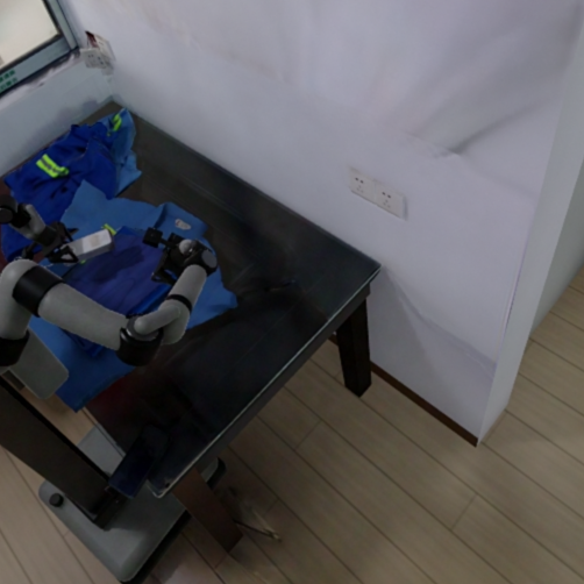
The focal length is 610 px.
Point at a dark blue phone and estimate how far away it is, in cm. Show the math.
Position in the image: (125, 474)
Opposite edges: (114, 498), (160, 430)
Span in pixels = √((160 - 114)² + (498 - 430)²) = 82 px
Physical span ≈ 20.0 cm
Depth = focal length · physical span / span in pixels = 610 · 20.0 / 82 = 148.8 cm
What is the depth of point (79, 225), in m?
2.08
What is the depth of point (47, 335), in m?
1.81
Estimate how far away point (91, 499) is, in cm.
190.5
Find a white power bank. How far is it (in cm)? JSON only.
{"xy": [85, 248], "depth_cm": 179.7}
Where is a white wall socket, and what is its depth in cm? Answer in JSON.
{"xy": [375, 189], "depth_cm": 155.5}
